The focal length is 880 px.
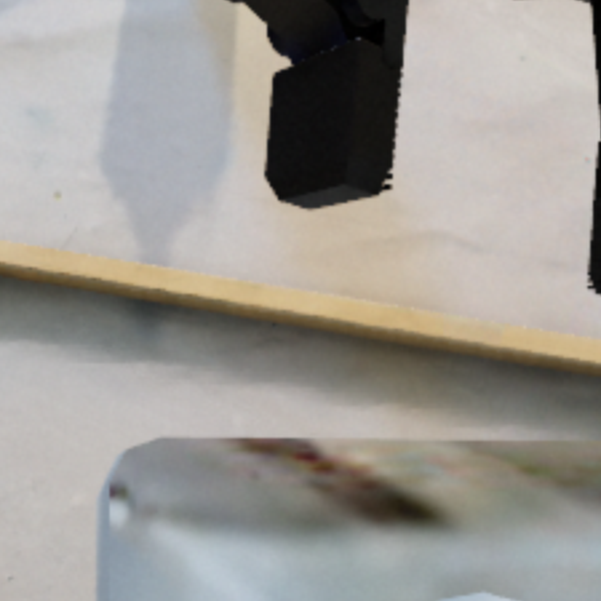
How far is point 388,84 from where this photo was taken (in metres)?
0.122

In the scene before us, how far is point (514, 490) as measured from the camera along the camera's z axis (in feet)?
0.528

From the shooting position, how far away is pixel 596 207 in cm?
18.2

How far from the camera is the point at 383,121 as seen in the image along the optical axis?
0.121 meters

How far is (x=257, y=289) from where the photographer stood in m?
0.398

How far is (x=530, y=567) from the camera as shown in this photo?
0.149 metres

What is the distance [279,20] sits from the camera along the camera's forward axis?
0.412 feet

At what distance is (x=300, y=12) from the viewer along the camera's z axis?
12.3 cm

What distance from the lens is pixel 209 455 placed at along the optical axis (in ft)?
0.546
